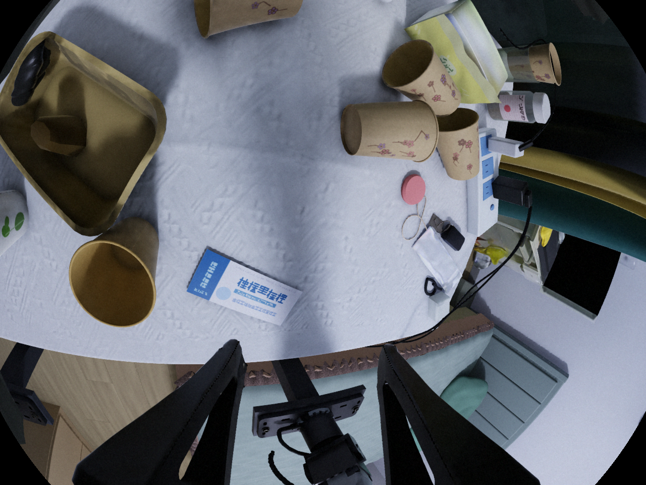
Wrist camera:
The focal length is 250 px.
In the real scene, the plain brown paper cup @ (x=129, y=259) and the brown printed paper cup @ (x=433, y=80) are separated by 35 cm, point to point.
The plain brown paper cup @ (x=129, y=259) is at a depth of 19 cm.
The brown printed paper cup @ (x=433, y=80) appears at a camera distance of 20 cm.
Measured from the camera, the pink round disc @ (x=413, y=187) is 30 cm away.
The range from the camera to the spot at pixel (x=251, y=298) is 27 cm.
